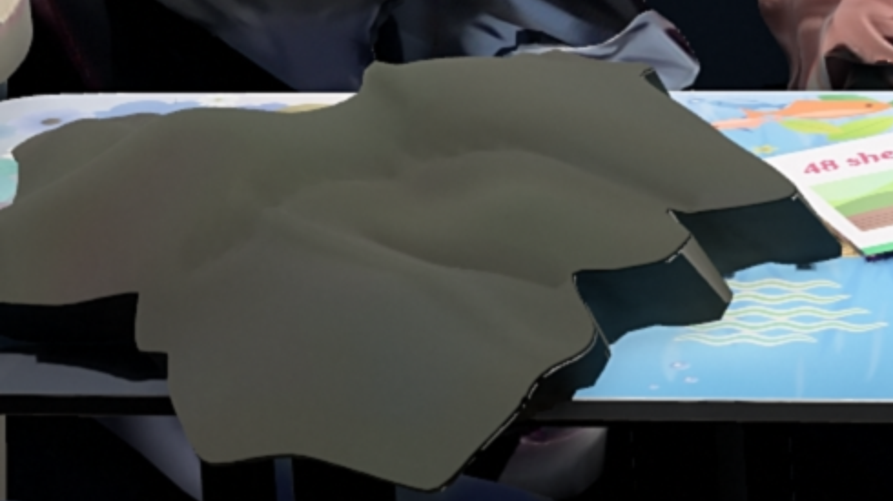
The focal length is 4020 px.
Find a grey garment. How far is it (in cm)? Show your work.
Pixel: (387, 341)
Edges: (71, 342), (805, 198)
Span in the image = sqrt((805 - 71)**2 + (342 - 198)**2) = 748 px
Actual span ~ 32.7 cm
Depth = focal length * actual span / span in the image = 4020 * 32.7 / 748 = 175.7 cm
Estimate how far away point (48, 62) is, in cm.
220.8
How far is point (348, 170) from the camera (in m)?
1.746
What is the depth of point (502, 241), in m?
1.714
